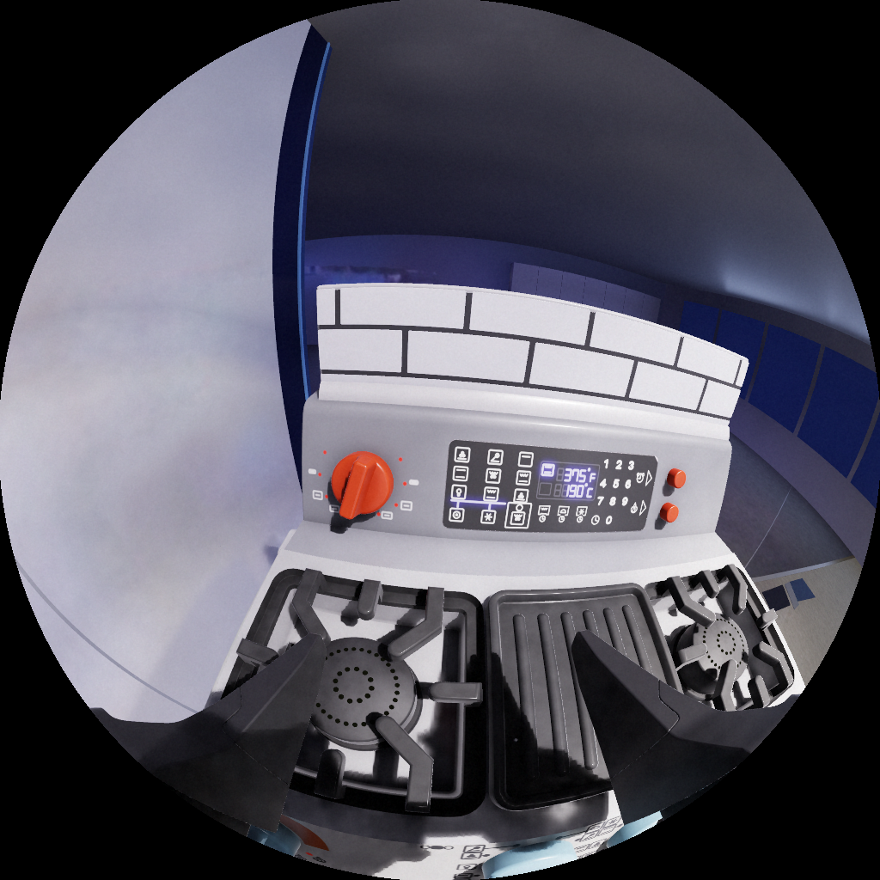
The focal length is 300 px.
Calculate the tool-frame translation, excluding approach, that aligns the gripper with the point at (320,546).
left by 8.1 cm; down by 1.9 cm
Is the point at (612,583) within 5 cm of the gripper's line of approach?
no
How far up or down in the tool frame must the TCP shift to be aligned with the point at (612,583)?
down by 3.8 cm
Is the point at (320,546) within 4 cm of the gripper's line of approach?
no
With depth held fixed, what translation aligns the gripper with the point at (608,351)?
right by 10.8 cm; up by 10.6 cm
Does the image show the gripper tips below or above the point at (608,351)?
below
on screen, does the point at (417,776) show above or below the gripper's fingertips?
below
